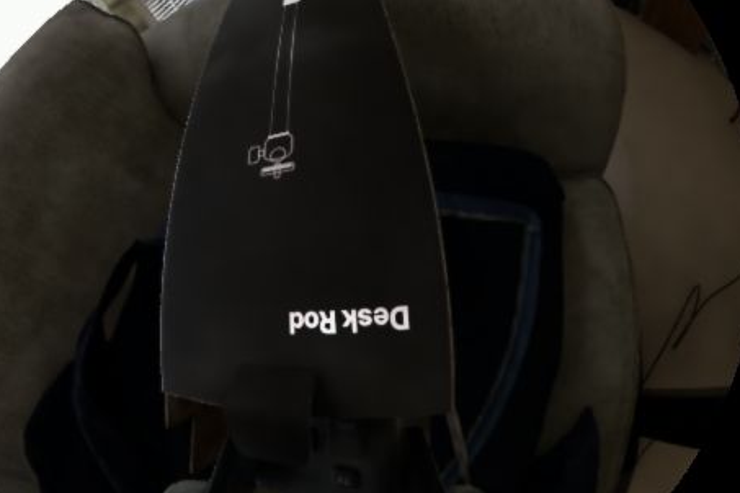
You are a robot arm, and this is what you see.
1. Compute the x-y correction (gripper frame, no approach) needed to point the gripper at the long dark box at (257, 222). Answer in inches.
The alignment correction needed for the long dark box at (257, 222) in gripper coordinates is 0.7 inches left and 2.9 inches up.
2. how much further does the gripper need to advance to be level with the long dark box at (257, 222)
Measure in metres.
The fingertips would come level with the long dark box at (257, 222) after a forward move of 0.010 metres.
